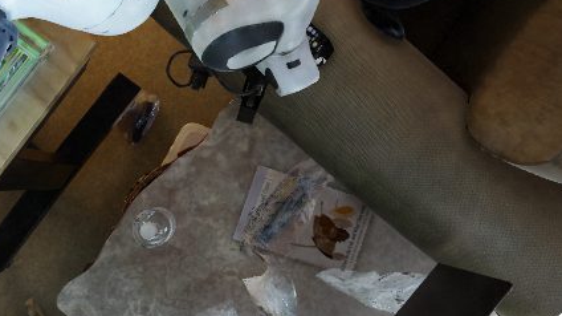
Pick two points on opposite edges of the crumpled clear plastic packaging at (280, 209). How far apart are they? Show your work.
True size ≈ 9.9 cm
Edge pixels: (263, 199), (308, 226)
Apparent size = √((308 − 263)² + (226 − 199)²) = 52 px
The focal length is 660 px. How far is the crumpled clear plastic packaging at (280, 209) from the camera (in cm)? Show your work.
Distance from the camera = focal length × true size ÷ apparent size = 660 × 9.9 ÷ 52 = 125.7 cm
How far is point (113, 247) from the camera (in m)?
1.272
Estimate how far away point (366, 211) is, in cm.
126.1
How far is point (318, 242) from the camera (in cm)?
125.9
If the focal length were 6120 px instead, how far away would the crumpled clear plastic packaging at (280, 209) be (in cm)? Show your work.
Distance from the camera = focal length × true size ÷ apparent size = 6120 × 9.9 ÷ 52 = 1165.2 cm
